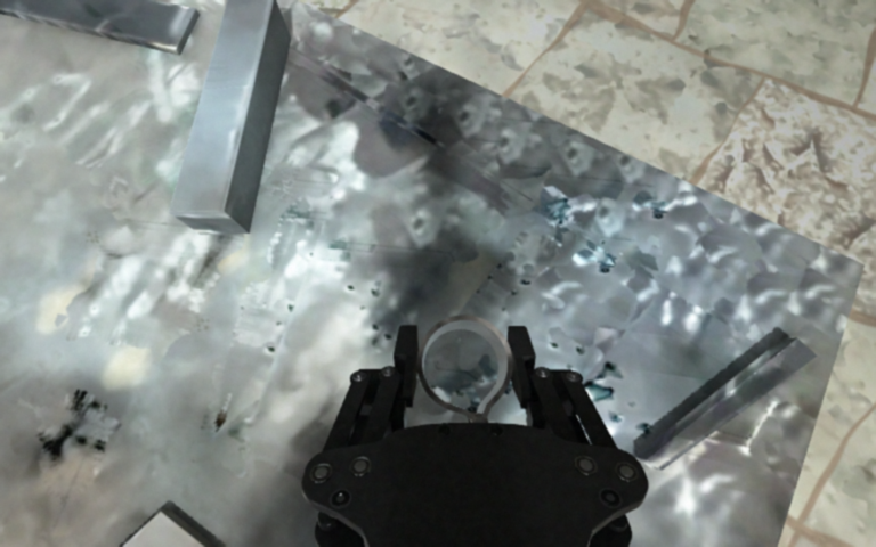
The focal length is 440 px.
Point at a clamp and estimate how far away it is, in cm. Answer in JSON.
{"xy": [479, 328], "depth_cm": 18.6}
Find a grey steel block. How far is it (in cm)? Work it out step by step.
Position in the image: (261, 54)
Opposite edges: (197, 108), (272, 124)
Size in pixels = √((272 - 197)² + (124 - 108)²) = 77 px
True size ≈ 5.1 cm
Distance from the camera = focal length × true size / size in pixels = 440 × 5.1 / 77 = 29.1 cm
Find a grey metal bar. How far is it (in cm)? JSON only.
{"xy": [773, 364], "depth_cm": 27.5}
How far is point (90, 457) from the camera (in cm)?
27.3
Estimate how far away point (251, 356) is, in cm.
29.1
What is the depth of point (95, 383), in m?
0.285
